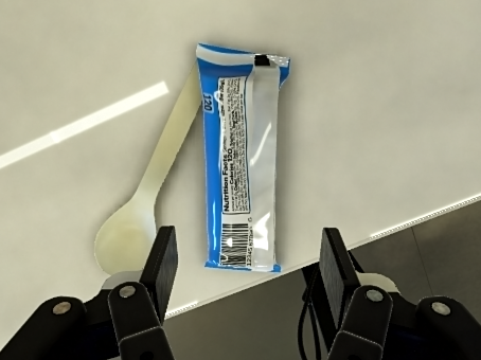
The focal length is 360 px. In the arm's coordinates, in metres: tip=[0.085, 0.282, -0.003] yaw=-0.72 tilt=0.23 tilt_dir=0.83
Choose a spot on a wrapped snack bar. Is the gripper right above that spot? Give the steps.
Wrapped snack bar: at (245, 148)
Spot straight below the gripper: (248, 207)
Offset right in the image ≈ -0.002 m
Offset up in the image ≈ 0.034 m
Image right, in the arm's axes = (cos(yaw), sin(yaw)) = (cos(-0.72), sin(-0.72)) = (0.752, -0.659)
Image up, in the arm's axes = (-sin(yaw), cos(yaw)) = (0.659, 0.752)
Move = offset right × image right + offset up × image up = -0.002 × (0.752, -0.659) + 0.034 × (0.659, 0.752) = (0.021, 0.027) m
Target = tip + move = (0.085, 0.282) + (0.021, 0.027) = (0.106, 0.309) m
Length of the move = √(0.021² + 0.027²) = 0.034 m
Lined up (within 0.02 m)? 0.034 ≥ 0.02, so no
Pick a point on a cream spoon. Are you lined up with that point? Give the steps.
Cream spoon: at (122, 234)
Spot straight below the gripper: (248, 207)
Offset right in the image ≈ -0.081 m
Offset up in the image ≈ -0.023 m
Image right, in the arm's axes = (cos(yaw), sin(yaw)) = (cos(-0.72), sin(-0.72)) = (0.752, -0.659)
Image up, in the arm's axes = (-sin(yaw), cos(yaw)) = (0.659, 0.752)
Move = offset right × image right + offset up × image up = -0.081 × (0.752, -0.659) + (-0.023) × (0.659, 0.752) = (-0.076, 0.036) m
Target = tip + move = (0.085, 0.282) + (-0.076, 0.036) = (0.009, 0.318) m
Length of the move = √((-0.076)² + 0.036²) = 0.084 m
Lined up (within 0.02 m)? 0.084 ≥ 0.02, so no
